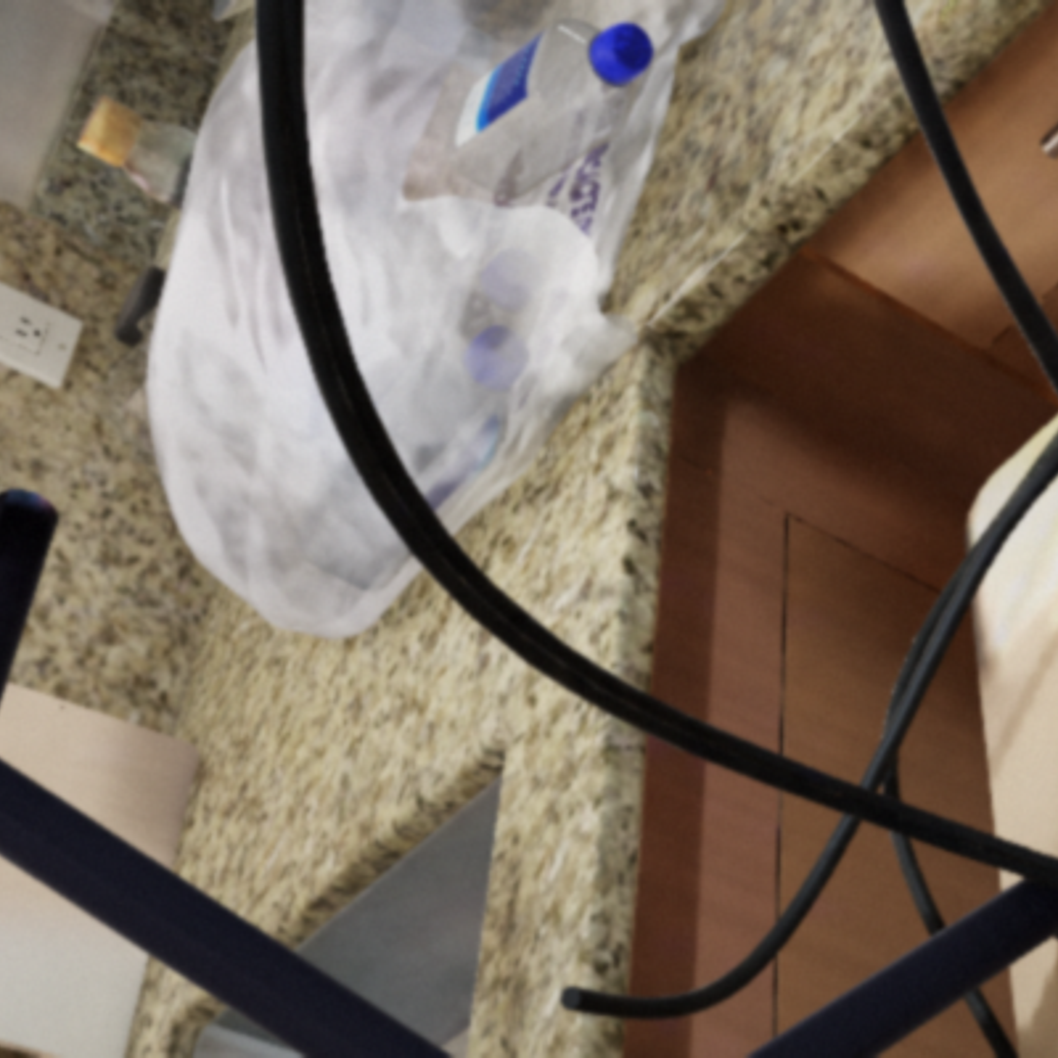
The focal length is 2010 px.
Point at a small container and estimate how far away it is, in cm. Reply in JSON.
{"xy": [125, 141], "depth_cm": 143.5}
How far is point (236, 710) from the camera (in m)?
1.321
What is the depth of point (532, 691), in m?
0.922
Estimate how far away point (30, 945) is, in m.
1.213
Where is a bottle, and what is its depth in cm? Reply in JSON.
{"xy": [517, 117], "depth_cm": 115.0}
